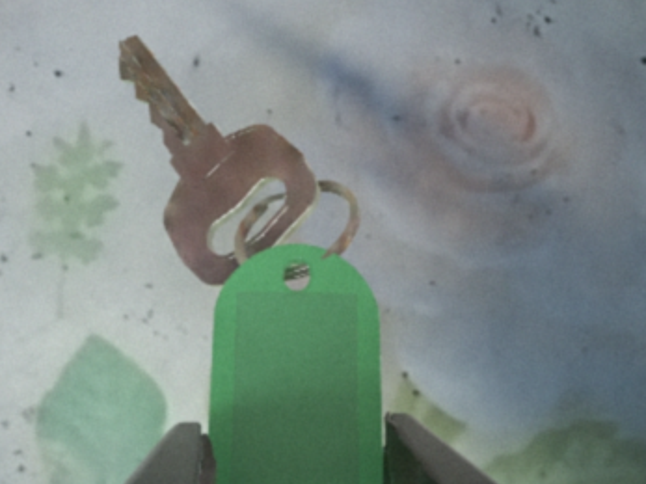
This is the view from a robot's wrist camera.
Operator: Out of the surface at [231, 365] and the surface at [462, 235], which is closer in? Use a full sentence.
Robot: The surface at [231, 365] and the surface at [462, 235] differ in depth, and the closer of them is the surface at [231, 365].
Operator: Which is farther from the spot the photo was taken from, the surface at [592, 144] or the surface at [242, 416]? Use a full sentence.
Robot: Of the surface at [592, 144] and the surface at [242, 416], the more remote from the camera is the surface at [592, 144].
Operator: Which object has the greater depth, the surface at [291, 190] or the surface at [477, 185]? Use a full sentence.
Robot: Measured from the camera, the farther of the surface at [291, 190] and the surface at [477, 185] is the surface at [477, 185].
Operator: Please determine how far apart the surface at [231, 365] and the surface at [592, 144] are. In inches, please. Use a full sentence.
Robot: The vector from the surface at [231, 365] to the surface at [592, 144] has a length of 6.4 inches.
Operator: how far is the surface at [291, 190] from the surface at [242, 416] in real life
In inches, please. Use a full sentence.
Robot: The distance separating the surface at [242, 416] and the surface at [291, 190] is roughly 1.4 inches.
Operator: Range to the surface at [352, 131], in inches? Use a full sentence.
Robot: The surface at [352, 131] has a depth from the camera of 9.3 inches.
